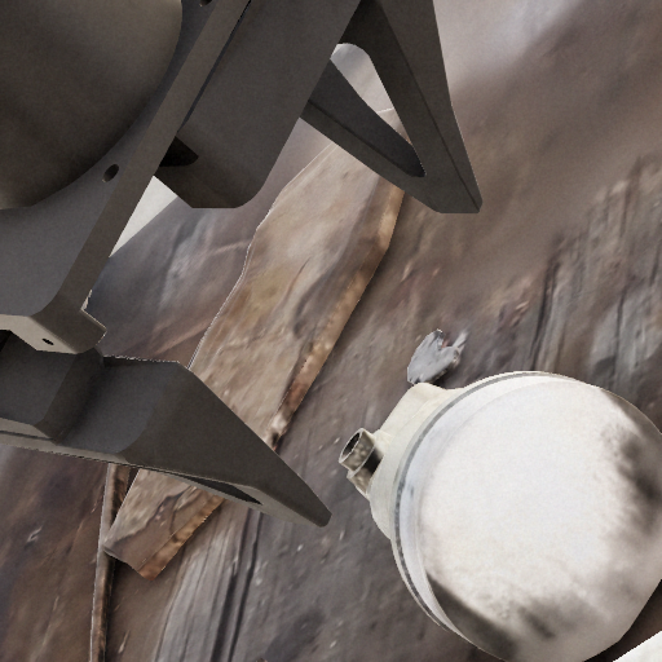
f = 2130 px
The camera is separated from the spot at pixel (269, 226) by 29.7 inches.
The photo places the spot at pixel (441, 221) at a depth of 26.0 inches.
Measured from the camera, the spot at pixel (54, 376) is 16.0 inches away.
